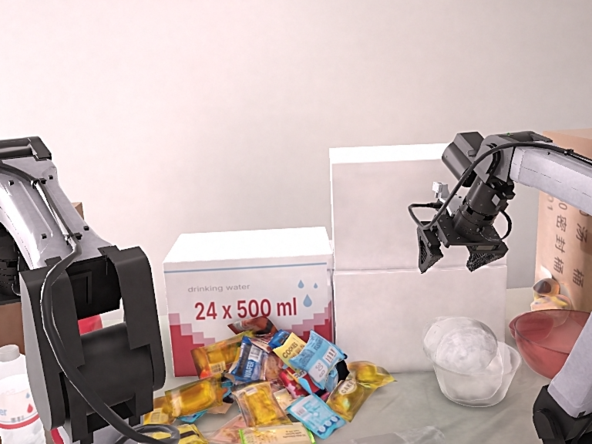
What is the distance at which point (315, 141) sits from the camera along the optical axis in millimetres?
2517

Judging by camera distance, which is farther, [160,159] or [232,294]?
[160,159]

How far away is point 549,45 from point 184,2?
1.538 metres

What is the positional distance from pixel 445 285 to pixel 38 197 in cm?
86.3

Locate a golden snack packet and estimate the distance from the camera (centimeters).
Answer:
[209,395], 108.0 centimeters

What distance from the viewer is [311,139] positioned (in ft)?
8.245

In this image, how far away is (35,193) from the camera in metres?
0.516

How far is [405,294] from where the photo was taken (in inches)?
46.75

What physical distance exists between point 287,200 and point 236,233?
119.6 centimetres

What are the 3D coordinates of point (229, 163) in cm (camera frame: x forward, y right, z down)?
(250.6, -28.3, -24.7)

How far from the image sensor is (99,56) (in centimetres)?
235.9

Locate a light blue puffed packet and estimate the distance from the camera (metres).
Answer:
(315, 353), 1.093 metres

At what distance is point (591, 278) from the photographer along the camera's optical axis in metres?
1.342

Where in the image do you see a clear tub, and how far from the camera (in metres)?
(479, 397), 1.067 metres

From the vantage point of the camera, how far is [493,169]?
84.3 cm

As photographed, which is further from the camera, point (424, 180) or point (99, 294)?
point (424, 180)

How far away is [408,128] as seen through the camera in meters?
2.540

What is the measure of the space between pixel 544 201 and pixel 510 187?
732 mm

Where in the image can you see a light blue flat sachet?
(308, 415)

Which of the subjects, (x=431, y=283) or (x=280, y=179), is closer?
(x=431, y=283)

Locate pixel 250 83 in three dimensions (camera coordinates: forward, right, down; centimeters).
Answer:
(243.7, -18.6, -57.2)
